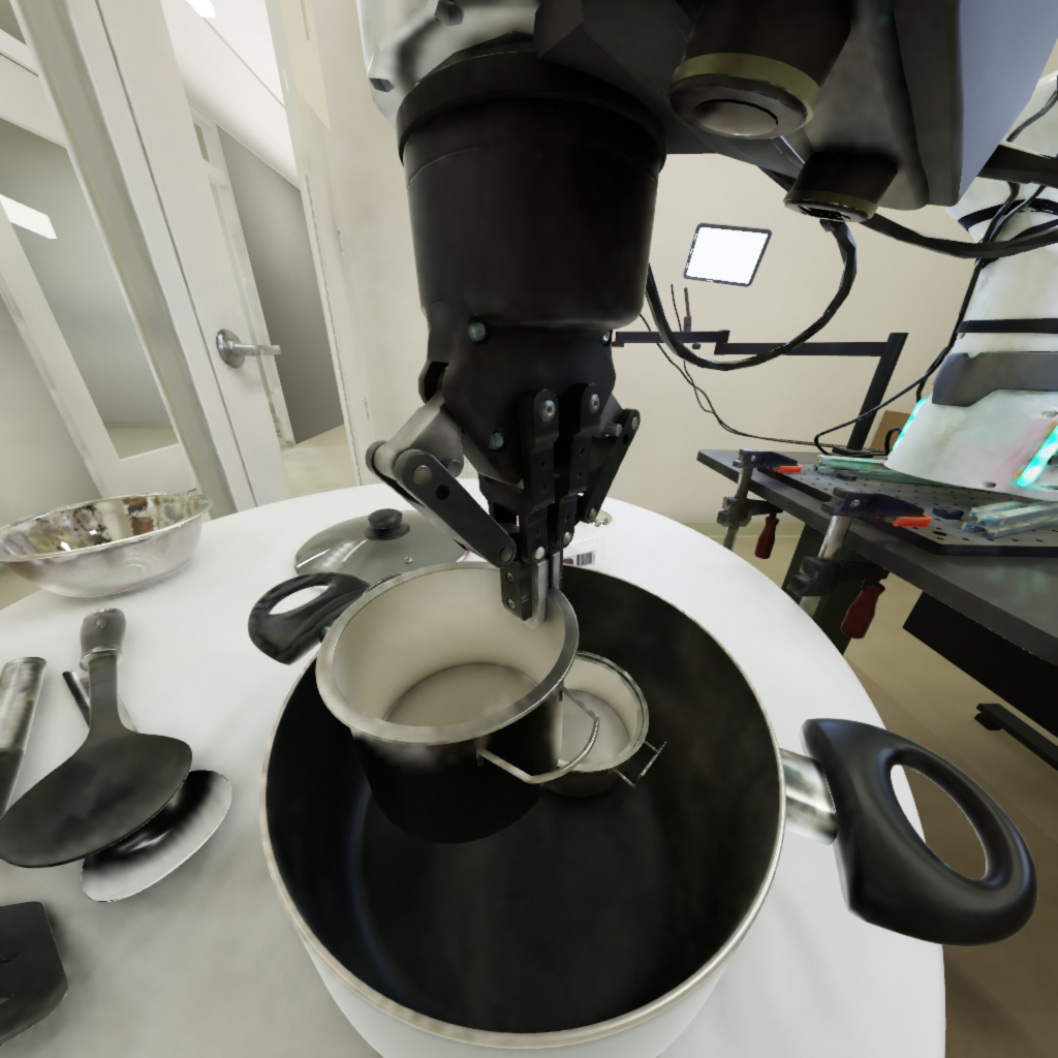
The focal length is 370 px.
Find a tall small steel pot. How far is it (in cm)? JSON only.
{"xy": [428, 665], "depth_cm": 20.5}
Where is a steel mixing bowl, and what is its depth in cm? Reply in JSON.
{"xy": [113, 530], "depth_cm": 50.3}
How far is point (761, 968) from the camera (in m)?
0.176
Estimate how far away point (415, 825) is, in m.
0.133
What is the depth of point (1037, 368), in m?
0.374
